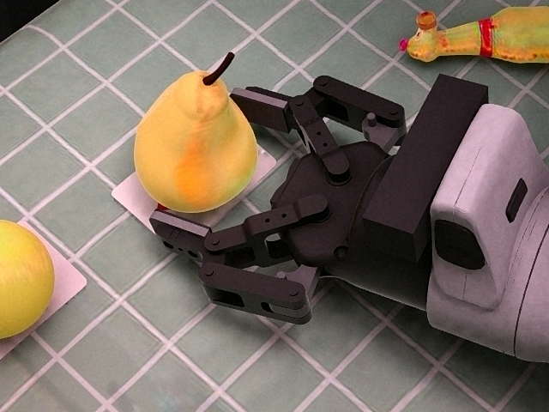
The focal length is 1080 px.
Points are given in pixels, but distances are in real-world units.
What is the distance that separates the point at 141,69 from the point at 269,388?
0.727 ft

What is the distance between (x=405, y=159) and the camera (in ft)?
1.64

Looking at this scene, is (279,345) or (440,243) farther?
(279,345)

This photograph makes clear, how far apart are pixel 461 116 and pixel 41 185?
26.0 centimetres

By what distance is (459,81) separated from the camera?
520 mm

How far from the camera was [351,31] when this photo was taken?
704 millimetres

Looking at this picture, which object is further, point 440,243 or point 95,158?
point 95,158

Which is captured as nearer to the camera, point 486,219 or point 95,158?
point 486,219

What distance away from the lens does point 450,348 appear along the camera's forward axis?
0.60 m

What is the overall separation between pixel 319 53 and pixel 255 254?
0.566 feet

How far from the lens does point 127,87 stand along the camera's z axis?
67.1 cm

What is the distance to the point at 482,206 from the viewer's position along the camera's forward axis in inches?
18.72

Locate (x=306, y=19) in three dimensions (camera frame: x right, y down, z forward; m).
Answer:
(0.021, -0.122, 0.706)

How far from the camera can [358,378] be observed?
592 mm

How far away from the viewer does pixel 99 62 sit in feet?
2.23

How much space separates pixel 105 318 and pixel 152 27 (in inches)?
7.99

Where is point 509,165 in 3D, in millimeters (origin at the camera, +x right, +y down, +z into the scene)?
(107, -19, 491)

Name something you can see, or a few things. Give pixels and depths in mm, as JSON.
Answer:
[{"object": "yellow pear", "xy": [173, 158], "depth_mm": 578}, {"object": "yellow rubber chicken", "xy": [513, 41], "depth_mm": 677}]
